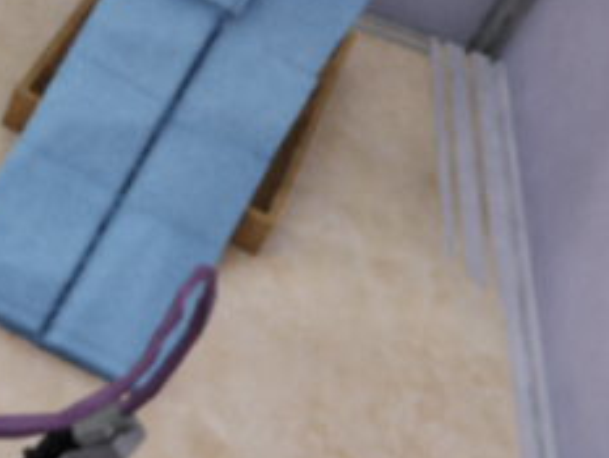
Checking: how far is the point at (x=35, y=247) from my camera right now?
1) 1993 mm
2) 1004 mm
2
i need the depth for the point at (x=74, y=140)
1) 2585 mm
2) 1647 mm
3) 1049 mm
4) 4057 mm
3
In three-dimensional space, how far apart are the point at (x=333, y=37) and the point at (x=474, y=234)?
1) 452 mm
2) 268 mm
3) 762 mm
2
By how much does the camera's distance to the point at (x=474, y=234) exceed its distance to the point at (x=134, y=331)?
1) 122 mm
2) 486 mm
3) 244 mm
3
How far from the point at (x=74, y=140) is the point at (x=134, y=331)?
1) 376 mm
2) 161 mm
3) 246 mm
2
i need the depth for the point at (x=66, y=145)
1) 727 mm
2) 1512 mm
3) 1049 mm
3
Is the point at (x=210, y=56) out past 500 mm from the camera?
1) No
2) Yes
2
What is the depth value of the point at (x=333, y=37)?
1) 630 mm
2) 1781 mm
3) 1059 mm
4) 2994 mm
3
